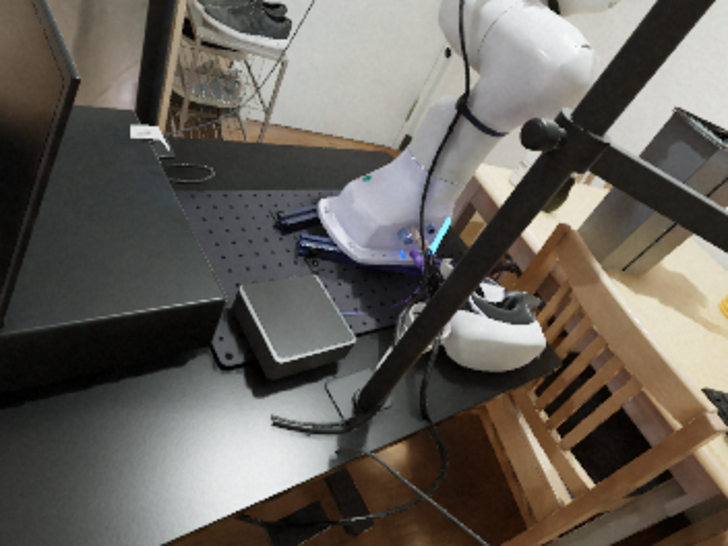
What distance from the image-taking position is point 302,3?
2.20 m

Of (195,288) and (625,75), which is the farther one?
(195,288)

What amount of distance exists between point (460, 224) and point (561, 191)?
0.29m

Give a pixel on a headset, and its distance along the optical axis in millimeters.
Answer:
(509, 342), 679 millimeters

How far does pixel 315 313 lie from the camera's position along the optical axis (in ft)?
2.00

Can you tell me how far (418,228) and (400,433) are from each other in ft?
1.03

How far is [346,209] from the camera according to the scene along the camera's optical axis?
29.29 inches

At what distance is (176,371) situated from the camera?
0.54 metres

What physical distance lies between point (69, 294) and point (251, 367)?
0.683 ft

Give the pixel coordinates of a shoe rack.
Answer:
(224, 40)

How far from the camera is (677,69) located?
5.573 feet

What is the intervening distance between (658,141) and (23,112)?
112.3cm

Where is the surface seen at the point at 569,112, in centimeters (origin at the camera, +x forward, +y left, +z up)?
(35.7, -15.4, 11.9)

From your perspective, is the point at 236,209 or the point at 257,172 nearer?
the point at 236,209

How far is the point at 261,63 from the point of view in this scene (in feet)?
7.65

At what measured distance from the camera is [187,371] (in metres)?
0.54

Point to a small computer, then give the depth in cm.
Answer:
(294,313), 59.5 cm

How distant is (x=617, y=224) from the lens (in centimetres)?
110.1

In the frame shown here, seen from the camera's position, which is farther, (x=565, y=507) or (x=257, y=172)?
(x=565, y=507)

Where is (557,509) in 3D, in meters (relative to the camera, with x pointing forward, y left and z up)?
(0.996, -0.406, -0.495)
